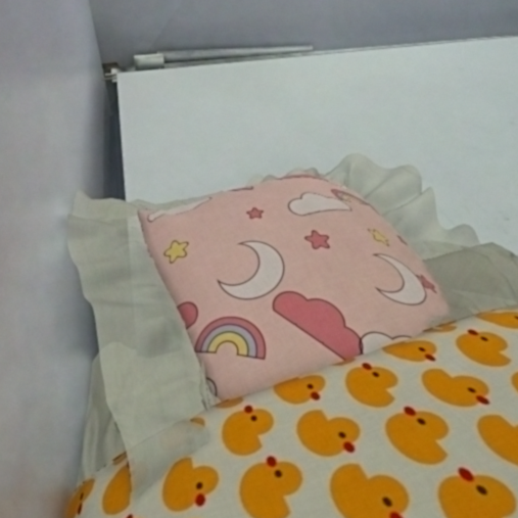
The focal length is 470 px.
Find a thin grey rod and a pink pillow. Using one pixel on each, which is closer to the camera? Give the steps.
Thin grey rod: pixel (212, 53), depth ≈ 47.2 cm
Pink pillow: pixel (233, 291), depth ≈ 18.6 cm
Depths: 18.6 < 47.2
Closer to the camera: pink pillow
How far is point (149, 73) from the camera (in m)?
0.43
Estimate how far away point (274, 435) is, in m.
0.14
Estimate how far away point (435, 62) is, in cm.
44.5
